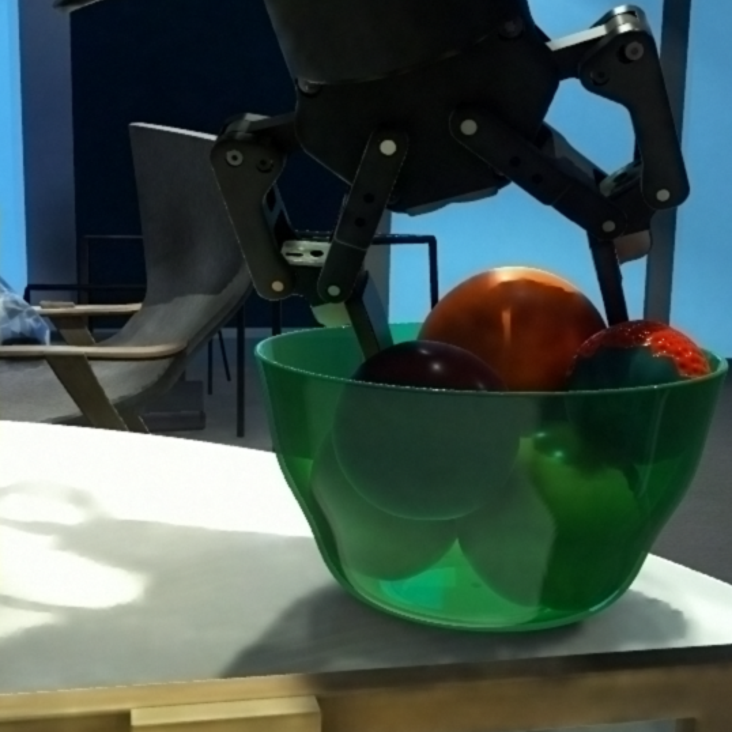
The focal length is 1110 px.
Question: Say which is more distant from the camera: the green bowl at pixel (x=377, y=504) or pixel (x=376, y=294).
Answer: pixel (x=376, y=294)

Question: Need depth of pixel (x=276, y=26) from the camera.
Answer: 32.4 cm

Question: Give me the range from the camera to pixel (x=72, y=389).
Answer: 212.7 cm

